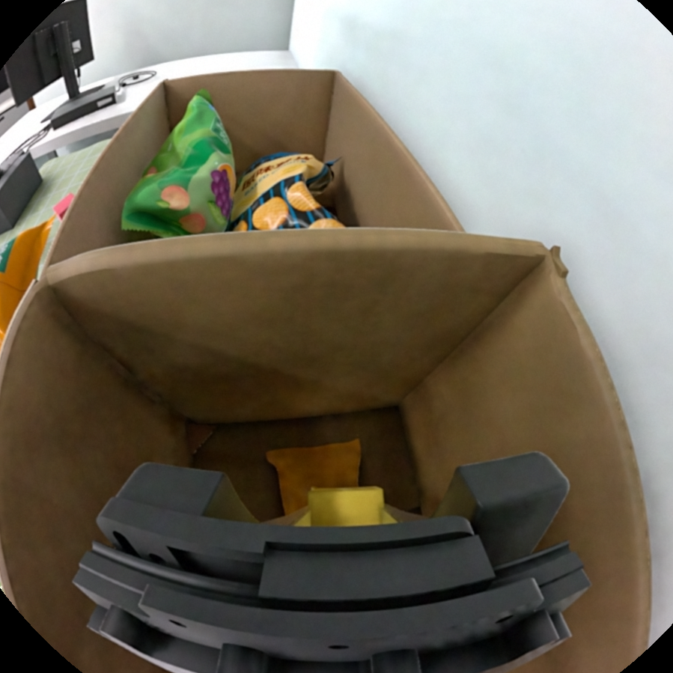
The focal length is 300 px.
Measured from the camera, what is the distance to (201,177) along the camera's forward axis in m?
0.190

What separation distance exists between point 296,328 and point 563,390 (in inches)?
3.65

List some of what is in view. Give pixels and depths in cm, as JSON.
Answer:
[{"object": "black rectangular box", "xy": [104, 95], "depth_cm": 40.6}, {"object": "green snack bag", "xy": [186, 180], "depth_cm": 18.1}]

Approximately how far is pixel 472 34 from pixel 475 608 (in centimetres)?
21.3

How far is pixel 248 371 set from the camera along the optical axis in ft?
0.430

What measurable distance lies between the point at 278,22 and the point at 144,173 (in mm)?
1136

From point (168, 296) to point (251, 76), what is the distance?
1.053 ft

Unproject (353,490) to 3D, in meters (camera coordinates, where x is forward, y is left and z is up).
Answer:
(0.126, -0.007, -0.071)

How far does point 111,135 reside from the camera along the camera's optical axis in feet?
2.929

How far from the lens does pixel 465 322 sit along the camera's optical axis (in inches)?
4.62

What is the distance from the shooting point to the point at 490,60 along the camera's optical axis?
0.293ft

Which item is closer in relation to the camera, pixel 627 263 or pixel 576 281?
pixel 627 263

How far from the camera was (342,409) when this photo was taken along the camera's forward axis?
0.217 metres

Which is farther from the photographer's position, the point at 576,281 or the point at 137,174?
the point at 137,174

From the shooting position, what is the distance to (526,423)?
0.307 ft

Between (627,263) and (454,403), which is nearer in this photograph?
(627,263)

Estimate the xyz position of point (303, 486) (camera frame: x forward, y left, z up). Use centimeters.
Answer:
(18.1, 2.2, -9.8)

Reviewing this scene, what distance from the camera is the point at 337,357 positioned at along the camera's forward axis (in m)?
0.132
